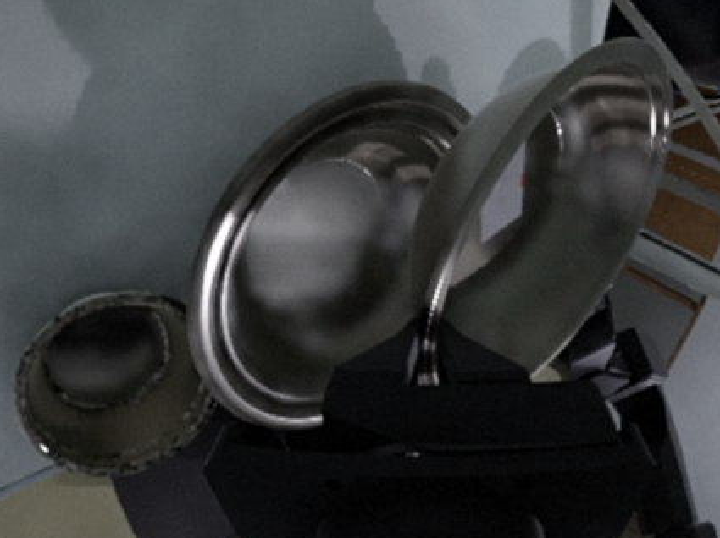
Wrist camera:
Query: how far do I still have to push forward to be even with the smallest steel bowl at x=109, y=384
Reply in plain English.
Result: The smallest steel bowl at x=109, y=384: 0.9 inches.
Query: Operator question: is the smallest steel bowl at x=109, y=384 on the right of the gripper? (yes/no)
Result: no
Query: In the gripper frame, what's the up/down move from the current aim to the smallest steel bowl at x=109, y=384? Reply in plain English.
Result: 2.7 inches down in the tool frame.
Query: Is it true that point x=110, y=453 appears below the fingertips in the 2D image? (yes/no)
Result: Yes.
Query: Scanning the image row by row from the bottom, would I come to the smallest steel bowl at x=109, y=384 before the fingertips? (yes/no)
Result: Yes.
